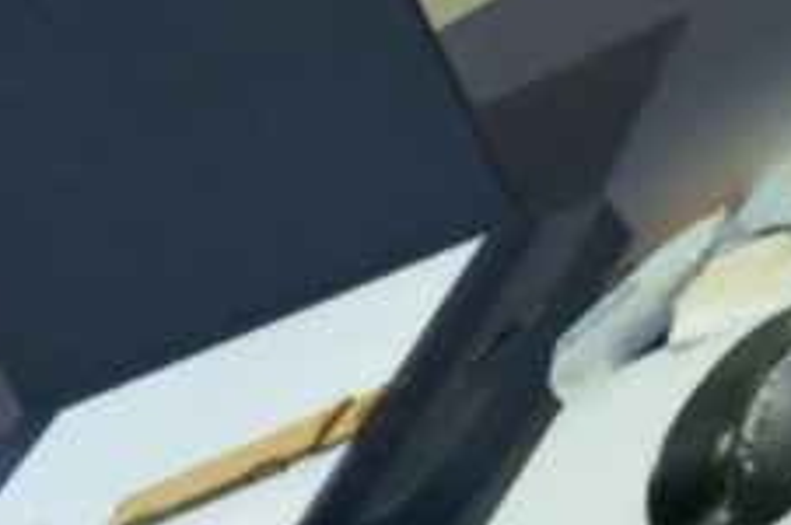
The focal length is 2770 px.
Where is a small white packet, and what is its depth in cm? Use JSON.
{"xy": [603, 330], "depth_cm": 93.4}
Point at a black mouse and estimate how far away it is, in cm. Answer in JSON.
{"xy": [750, 425], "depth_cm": 76.8}
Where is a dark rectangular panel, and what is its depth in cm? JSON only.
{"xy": [180, 190], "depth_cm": 116.0}
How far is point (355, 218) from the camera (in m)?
1.096
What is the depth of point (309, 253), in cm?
112.4
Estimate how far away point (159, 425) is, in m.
1.141
